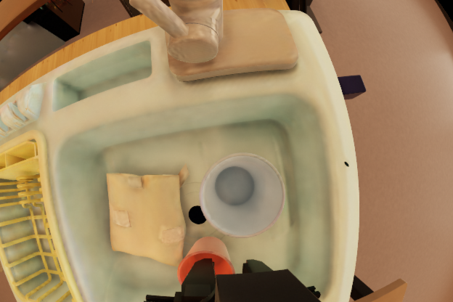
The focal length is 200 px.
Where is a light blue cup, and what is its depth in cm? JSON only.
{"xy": [236, 194], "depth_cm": 17.8}
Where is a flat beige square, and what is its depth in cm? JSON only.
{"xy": [154, 218], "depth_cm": 16.9}
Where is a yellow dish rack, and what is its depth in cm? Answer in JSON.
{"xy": [19, 166], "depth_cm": 13.8}
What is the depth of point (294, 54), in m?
0.11
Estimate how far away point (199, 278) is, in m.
0.11
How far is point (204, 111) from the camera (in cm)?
13.8
